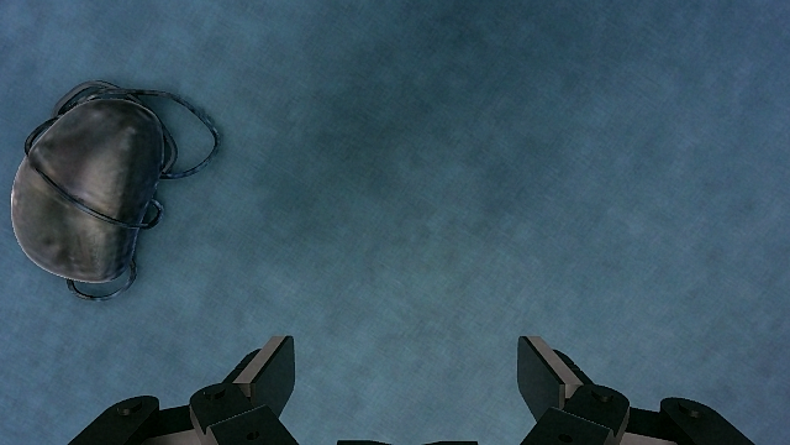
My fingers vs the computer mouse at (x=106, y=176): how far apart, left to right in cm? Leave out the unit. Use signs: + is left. 16.0
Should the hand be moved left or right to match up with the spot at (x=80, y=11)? left
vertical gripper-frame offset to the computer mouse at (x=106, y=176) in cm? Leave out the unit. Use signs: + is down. -7.1
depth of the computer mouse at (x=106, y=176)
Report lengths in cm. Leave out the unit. 20.0
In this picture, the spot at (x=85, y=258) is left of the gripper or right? left
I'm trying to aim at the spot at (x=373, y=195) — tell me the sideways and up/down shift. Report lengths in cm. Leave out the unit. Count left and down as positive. 1.9, -6.0
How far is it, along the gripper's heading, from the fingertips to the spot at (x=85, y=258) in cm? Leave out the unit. 5.9
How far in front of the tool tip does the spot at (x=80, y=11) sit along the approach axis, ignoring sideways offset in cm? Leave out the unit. 8.8
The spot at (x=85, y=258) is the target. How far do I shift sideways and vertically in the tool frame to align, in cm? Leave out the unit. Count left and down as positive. 17.8, -2.5
